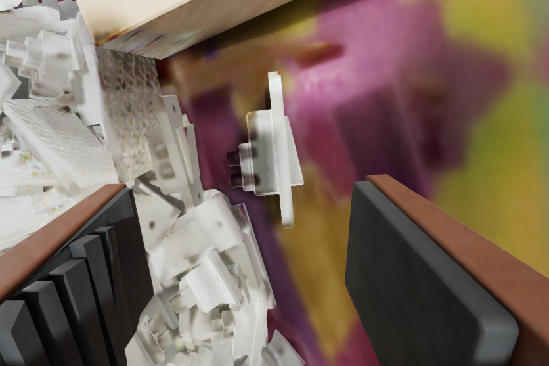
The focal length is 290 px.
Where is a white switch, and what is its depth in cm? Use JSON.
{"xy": [274, 146], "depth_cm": 10.6}
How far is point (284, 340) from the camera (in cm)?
16.0
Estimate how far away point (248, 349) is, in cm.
14.6
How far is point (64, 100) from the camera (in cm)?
13.6
